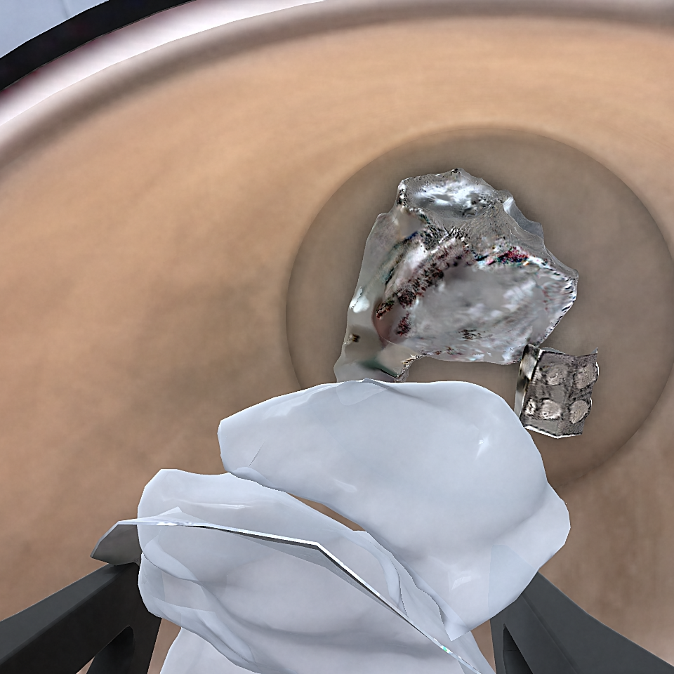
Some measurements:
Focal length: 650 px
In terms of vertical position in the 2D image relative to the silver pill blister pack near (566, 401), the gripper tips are further down.
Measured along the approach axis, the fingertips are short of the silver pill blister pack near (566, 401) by 17.1 cm.
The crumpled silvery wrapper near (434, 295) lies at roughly 28.8 cm from the camera.
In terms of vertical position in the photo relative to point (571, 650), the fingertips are further up.
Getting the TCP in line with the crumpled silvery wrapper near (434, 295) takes 3.3 cm to the right and 0.3 cm up.
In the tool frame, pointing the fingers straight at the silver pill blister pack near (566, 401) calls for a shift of 9.5 cm to the right and 4.7 cm down.
